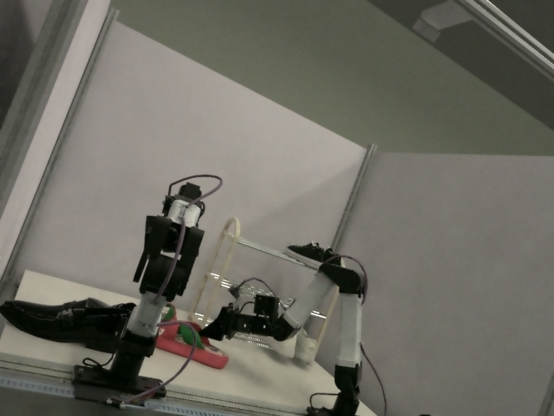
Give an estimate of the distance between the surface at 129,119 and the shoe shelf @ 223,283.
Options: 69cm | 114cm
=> 69cm
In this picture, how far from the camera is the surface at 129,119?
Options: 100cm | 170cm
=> 170cm
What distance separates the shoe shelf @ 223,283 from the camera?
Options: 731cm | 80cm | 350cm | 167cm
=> 167cm
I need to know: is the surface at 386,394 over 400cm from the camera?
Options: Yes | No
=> No
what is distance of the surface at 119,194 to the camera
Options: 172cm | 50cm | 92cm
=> 172cm
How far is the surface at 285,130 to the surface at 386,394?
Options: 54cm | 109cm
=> 109cm
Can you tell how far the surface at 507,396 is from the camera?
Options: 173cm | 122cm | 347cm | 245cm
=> 122cm
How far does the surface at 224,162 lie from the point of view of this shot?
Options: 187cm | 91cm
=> 187cm
